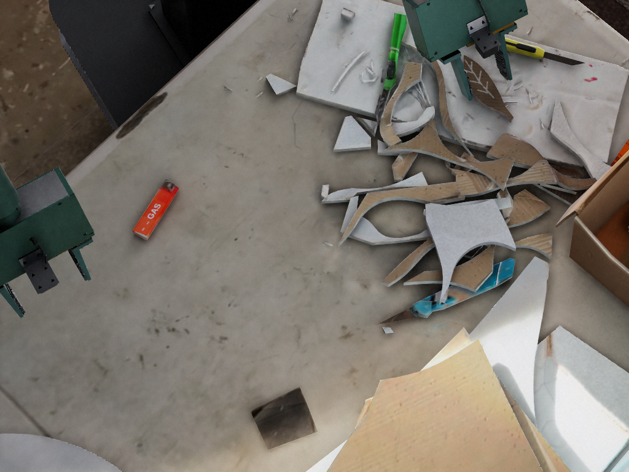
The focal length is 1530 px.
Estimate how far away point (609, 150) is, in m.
2.08
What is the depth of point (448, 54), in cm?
201.2
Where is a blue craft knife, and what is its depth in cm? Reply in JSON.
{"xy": [428, 306], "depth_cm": 201.4}
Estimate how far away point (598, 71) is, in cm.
211.9
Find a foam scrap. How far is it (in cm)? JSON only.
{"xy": [445, 192], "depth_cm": 206.6}
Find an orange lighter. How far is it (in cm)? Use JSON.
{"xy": [150, 217], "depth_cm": 205.8}
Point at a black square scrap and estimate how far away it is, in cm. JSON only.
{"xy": [294, 413], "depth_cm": 198.1}
